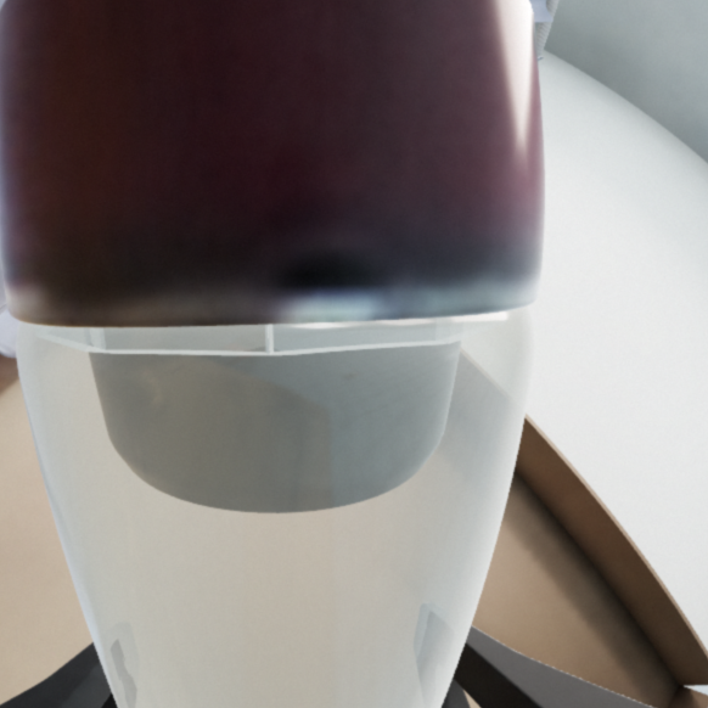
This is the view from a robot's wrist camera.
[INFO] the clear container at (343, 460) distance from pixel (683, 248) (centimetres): 110.4
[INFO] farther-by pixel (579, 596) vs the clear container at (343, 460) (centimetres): 41.4
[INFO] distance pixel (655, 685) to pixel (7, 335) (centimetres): 81.1
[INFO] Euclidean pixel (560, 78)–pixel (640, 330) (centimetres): 94.5
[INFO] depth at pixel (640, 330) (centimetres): 70.1
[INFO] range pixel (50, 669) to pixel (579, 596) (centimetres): 53.2
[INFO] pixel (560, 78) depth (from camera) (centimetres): 123.4
